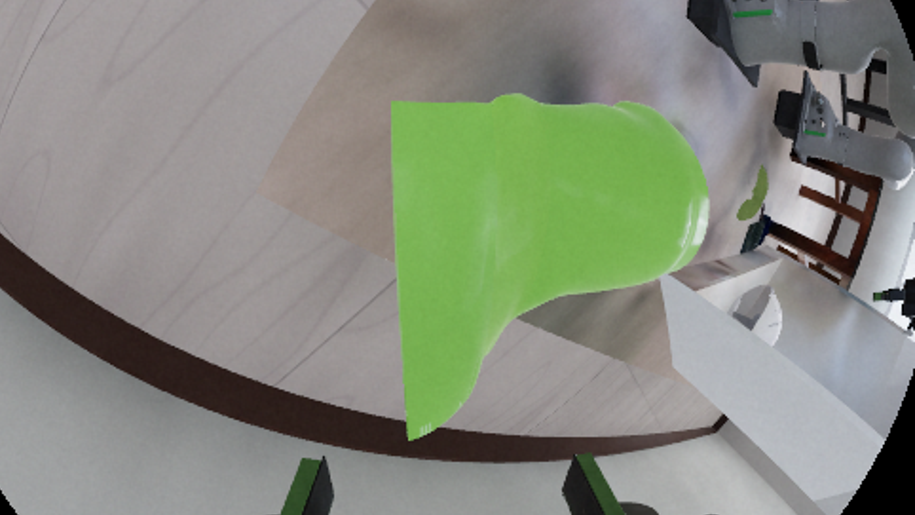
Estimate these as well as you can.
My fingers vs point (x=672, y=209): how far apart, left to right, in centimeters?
27.1cm right

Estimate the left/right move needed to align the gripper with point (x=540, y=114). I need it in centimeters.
9.7cm right

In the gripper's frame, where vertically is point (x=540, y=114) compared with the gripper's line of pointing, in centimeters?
16.6cm up

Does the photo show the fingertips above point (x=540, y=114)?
no

